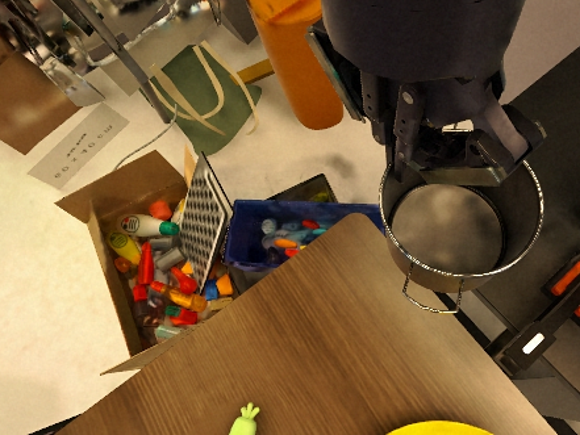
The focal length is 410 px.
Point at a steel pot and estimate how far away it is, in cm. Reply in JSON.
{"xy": [467, 239], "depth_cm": 29.8}
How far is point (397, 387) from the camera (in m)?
0.343
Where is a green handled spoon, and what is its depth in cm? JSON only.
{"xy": [245, 426], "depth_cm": 32.9}
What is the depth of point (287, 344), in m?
0.369
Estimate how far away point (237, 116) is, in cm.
134.8
